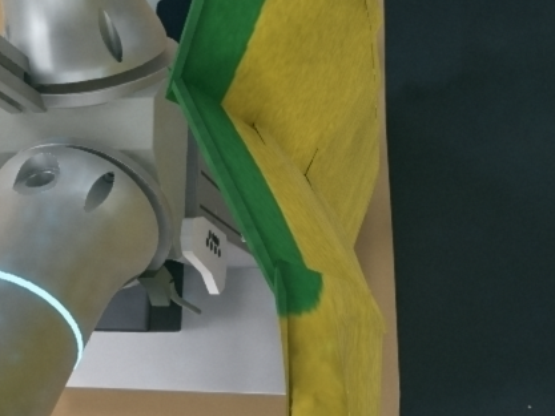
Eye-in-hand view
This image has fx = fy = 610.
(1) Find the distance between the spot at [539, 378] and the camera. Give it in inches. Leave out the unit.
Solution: 21.0
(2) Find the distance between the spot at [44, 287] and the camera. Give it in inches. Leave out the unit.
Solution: 17.6
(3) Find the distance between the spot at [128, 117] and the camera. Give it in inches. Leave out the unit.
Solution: 22.8
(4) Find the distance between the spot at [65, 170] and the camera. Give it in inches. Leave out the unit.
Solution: 20.9
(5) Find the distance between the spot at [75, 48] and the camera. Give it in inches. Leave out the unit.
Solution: 21.9
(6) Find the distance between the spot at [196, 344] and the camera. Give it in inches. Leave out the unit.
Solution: 47.8
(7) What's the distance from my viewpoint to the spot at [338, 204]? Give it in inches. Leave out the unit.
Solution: 15.2
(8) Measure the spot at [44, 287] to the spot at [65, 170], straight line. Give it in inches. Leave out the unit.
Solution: 4.9
